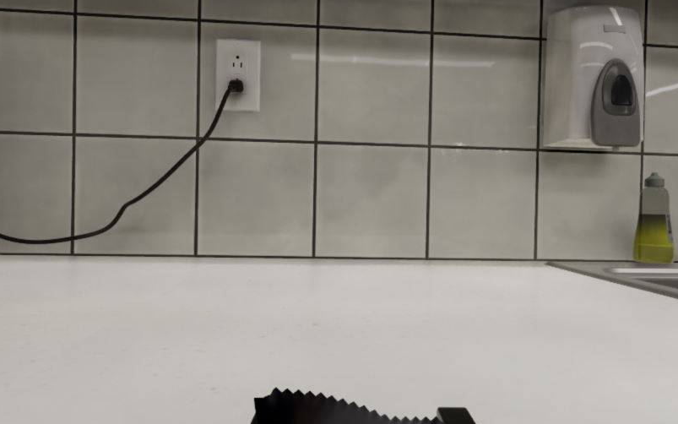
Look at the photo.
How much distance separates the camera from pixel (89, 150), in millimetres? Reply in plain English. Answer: Pixel (89, 150) appears at a camera distance of 725 millimetres.
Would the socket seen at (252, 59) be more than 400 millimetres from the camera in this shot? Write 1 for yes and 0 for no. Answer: 1
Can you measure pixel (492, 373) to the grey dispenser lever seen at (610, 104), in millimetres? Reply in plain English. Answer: A string stretched from pixel (492, 373) to the grey dispenser lever seen at (610, 104) would measure 606 millimetres.
